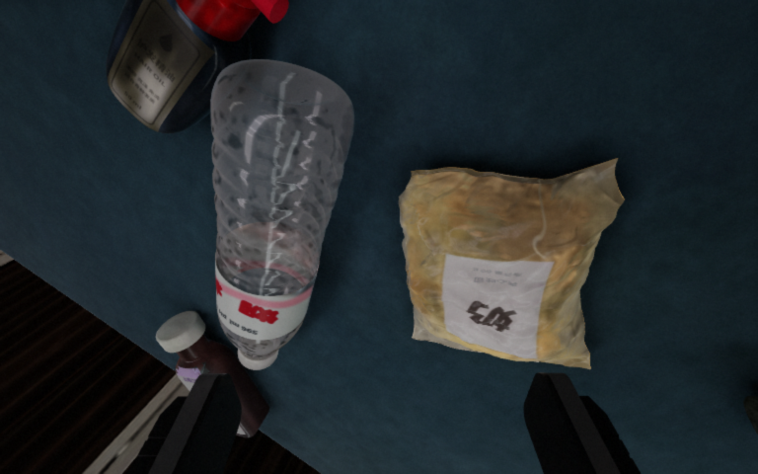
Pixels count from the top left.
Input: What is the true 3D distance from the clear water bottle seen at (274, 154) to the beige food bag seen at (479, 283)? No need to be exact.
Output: 4 in
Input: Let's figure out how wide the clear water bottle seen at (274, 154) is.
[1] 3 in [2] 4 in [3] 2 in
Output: 3
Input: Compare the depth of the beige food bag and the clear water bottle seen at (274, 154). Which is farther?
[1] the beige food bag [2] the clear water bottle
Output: 1
